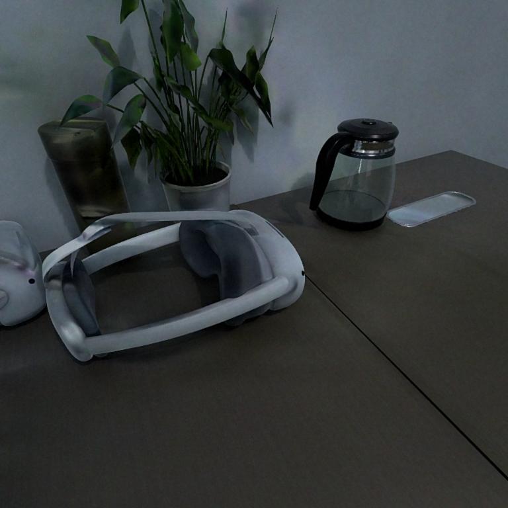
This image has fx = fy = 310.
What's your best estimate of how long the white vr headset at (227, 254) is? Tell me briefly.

Estimated 27.9 cm.

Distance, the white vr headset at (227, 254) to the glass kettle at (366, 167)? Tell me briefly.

29.8 cm or so.

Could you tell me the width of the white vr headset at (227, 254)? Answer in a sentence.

My estimate is 14.3 cm.

